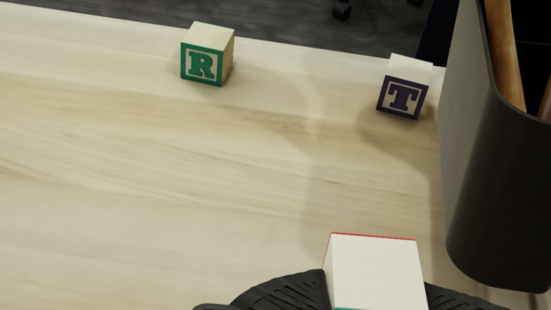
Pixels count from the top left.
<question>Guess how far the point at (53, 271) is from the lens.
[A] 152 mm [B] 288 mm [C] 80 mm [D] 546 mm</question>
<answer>[B] 288 mm</answer>
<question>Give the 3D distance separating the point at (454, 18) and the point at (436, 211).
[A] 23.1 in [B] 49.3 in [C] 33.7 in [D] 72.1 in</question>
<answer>[B] 49.3 in</answer>
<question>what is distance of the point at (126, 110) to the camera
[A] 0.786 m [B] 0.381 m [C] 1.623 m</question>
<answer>[B] 0.381 m</answer>
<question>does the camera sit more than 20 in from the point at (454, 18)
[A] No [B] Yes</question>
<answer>[B] Yes</answer>
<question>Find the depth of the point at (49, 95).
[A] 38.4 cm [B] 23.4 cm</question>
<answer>[A] 38.4 cm</answer>
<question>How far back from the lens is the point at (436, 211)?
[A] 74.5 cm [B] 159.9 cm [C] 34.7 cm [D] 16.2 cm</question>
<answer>[C] 34.7 cm</answer>
